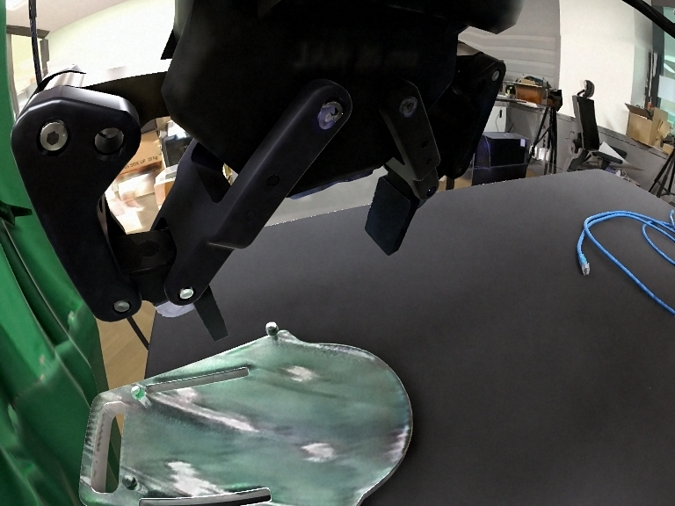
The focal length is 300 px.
Query: What's the z-distance of the blue cord near 665,307 from the camera? Use cm.
Result: 23.8 centimeters
Query: Let me know the depth of point 542,387. Use cm.
Result: 20.9 centimeters
Query: i need the depth for point 420,31
Use cm.
Result: 5.8 centimeters
Query: Please report the distance between the lens and point 536,381. Use cm.
Result: 21.6 centimeters
